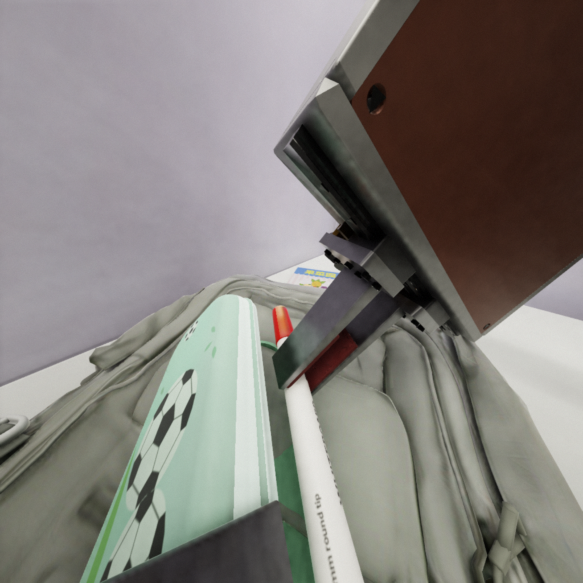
* **the point at [352, 301] range from camera:** 8 cm
* **camera proximity the point at [422, 537] vs the red-capped white marker near [336, 547]:** the red-capped white marker near [336, 547]
* **the point at [29, 493] depth value:** 10 cm
